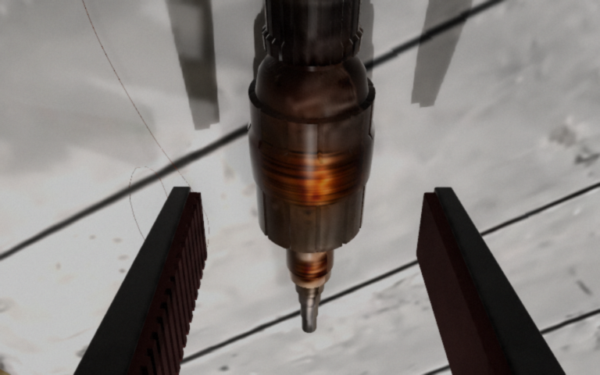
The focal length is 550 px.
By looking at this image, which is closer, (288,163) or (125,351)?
(125,351)

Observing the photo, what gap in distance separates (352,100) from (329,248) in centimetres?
4.8

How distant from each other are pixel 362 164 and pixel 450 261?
0.039 meters

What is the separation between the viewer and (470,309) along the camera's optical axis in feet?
0.354

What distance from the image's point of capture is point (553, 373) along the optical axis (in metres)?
0.093

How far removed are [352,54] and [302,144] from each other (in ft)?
0.083

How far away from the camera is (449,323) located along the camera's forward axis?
0.401 ft

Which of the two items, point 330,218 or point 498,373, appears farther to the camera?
point 330,218

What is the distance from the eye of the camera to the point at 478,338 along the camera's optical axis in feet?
0.336

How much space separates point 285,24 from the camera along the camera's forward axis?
4.96 inches

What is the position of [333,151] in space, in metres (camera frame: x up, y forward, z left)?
(0.009, 0.141, -0.009)

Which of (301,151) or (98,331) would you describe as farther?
(301,151)

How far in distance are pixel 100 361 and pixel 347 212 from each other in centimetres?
8.3

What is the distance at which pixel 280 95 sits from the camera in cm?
13.5

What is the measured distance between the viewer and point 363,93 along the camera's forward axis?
14.1 centimetres

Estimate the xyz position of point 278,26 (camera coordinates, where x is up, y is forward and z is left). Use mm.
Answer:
(37, 128, 5)

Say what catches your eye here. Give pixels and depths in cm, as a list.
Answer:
- brown motor rotor (292, 162): 14.2 cm

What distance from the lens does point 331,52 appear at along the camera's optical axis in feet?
0.422
